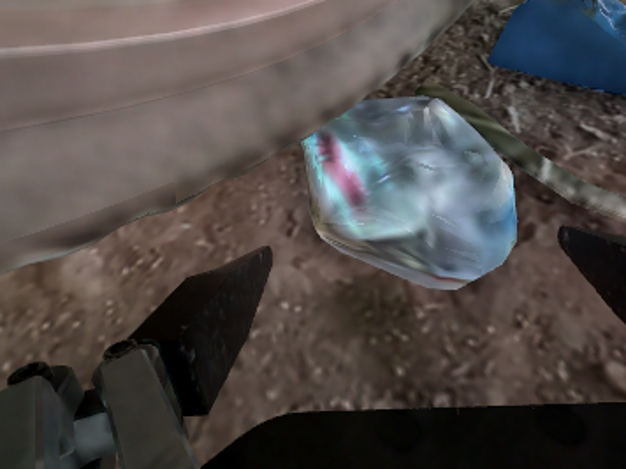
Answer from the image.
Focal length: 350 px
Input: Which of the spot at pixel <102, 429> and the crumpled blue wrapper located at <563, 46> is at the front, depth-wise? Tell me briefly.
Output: The spot at pixel <102, 429>, by the look of it.
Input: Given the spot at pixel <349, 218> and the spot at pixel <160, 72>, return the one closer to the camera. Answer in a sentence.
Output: The spot at pixel <160, 72> is closer.
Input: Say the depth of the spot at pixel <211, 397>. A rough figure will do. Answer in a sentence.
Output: It's about 8 centimetres away.
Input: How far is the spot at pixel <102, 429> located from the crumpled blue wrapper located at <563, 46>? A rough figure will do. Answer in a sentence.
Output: It comes to 24 centimetres.
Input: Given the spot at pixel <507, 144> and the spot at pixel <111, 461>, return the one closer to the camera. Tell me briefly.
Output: Going with the spot at pixel <111, 461>.
